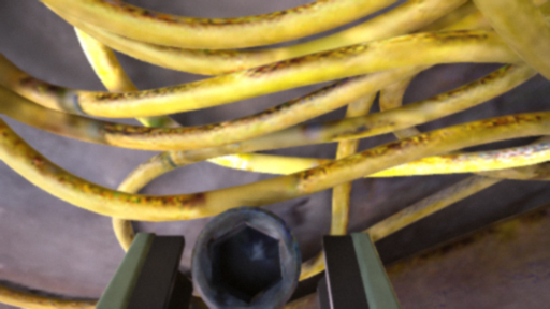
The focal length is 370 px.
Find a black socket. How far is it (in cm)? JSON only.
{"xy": [248, 273], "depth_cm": 8.6}
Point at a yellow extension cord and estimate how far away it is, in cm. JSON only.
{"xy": [413, 45], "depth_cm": 6.9}
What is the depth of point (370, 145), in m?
0.124
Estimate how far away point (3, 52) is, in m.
0.096
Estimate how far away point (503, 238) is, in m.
0.112
